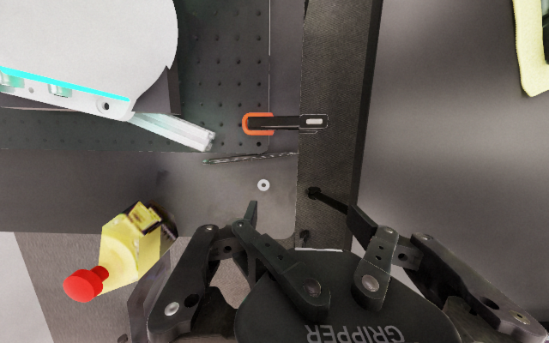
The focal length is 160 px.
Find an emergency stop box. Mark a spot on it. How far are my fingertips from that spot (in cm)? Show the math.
Where the fingertips would meet: pixel (302, 205), depth ≈ 16.9 cm
Emergency stop box: pixel (118, 259), depth ≈ 20.6 cm
Forward = object depth − fingertip depth = 20.6 − 16.9 = 3.7 cm
Right of the fingertips ≈ -22.3 cm
Down from the fingertips ≈ 7.7 cm
Distance = √(forward² + right² + down²) = √(3.7² + (-22.3)² + 7.7²) = 23.9 cm
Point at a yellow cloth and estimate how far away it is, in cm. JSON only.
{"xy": [539, 69], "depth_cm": 22.4}
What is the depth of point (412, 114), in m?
0.244
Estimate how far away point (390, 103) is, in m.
0.241
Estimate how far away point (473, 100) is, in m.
0.236
